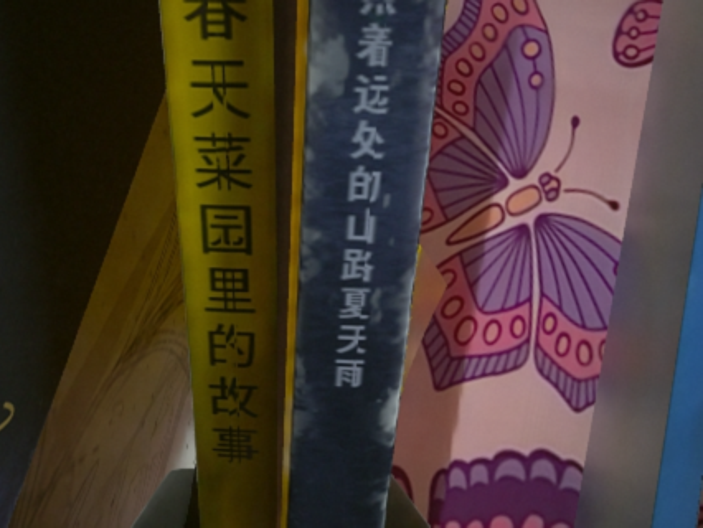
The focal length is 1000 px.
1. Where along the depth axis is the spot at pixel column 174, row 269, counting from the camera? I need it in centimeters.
23 cm
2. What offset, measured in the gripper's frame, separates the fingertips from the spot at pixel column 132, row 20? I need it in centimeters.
2 cm to the left, 7 cm up, 2 cm forward
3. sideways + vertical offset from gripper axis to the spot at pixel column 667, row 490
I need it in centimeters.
12 cm to the right, 10 cm down
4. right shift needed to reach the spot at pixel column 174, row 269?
nope
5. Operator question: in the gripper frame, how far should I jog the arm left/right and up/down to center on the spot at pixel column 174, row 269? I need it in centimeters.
3 cm to the left, 1 cm down
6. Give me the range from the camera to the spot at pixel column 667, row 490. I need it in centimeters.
30 cm
